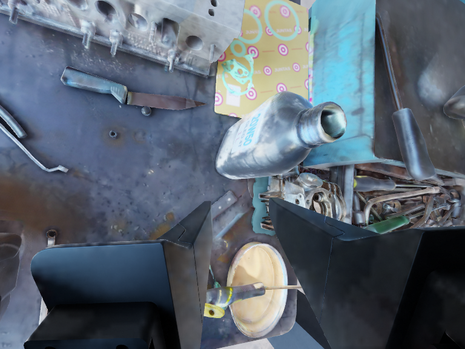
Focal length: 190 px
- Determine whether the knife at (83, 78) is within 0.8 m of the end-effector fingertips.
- Yes.
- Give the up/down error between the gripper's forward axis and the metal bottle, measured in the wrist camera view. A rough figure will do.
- 0.03 m up.
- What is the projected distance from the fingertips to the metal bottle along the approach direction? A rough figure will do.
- Around 0.11 m.
